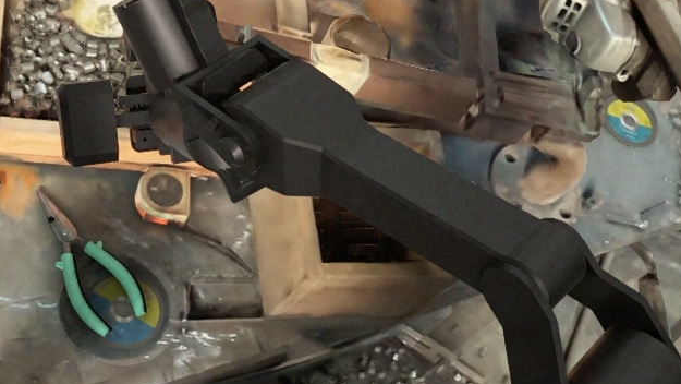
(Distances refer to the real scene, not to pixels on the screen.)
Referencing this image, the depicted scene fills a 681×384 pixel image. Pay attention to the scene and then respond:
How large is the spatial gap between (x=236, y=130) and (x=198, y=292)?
33.6cm

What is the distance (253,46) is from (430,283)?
0.308 metres

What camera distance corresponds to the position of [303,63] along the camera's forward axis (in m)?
0.616

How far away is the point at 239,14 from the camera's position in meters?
1.055

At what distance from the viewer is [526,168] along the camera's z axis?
3.573 ft

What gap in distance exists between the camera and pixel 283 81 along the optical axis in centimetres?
60.2

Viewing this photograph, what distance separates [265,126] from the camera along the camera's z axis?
1.892 feet

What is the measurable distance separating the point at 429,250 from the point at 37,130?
0.450 meters

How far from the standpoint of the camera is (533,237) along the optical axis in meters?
0.523

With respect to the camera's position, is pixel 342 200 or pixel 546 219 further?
pixel 342 200

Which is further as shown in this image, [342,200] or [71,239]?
[71,239]

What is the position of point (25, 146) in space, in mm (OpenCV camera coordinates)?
(-283, -40, 883)

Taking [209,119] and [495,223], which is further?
[209,119]

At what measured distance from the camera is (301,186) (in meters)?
0.593

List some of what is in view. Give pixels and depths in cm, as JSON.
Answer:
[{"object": "green handled pliers", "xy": [55, 215], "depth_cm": 87.7}, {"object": "small beige tape measure", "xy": [154, 192], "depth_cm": 90.6}]

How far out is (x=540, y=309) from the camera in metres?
0.507

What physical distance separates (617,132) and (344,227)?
38.6 cm

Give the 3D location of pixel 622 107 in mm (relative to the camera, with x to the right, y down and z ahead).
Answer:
(331, -100, 1195)
